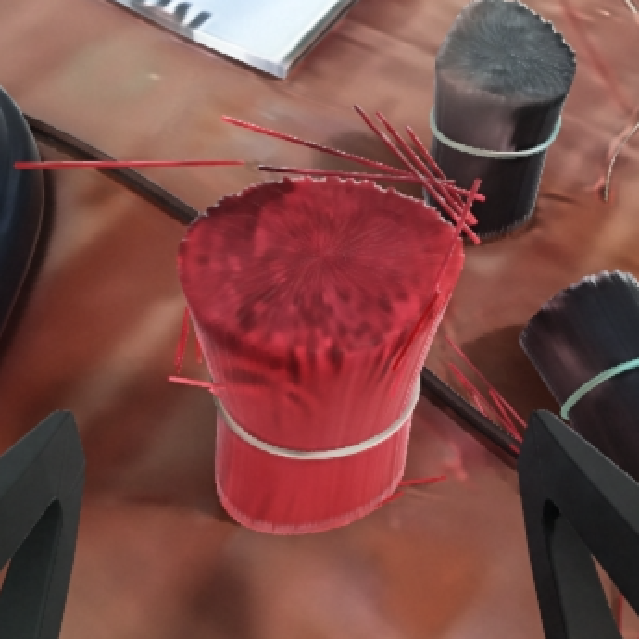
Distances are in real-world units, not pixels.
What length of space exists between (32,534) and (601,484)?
86 mm

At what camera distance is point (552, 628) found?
0.12 meters

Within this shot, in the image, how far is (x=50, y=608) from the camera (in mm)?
115

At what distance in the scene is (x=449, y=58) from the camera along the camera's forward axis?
235 mm

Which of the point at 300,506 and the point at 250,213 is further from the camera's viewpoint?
the point at 300,506

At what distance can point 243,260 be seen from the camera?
0.15 m

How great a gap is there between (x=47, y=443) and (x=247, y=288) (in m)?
0.05

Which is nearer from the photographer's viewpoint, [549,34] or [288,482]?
[288,482]

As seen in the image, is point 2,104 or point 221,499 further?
point 2,104

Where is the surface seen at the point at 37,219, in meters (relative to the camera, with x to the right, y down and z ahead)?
(-0.097, -0.034, 0.265)

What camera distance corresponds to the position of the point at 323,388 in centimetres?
14.7

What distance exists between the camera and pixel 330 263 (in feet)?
0.49

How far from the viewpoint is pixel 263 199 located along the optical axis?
0.16 m

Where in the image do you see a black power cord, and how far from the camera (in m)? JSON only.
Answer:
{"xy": [430, 382], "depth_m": 0.234}

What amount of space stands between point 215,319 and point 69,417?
0.106ft

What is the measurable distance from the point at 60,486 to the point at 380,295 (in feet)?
0.21

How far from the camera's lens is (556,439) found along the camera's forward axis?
0.381ft

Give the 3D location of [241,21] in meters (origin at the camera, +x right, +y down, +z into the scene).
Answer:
(-0.033, -0.125, 0.330)
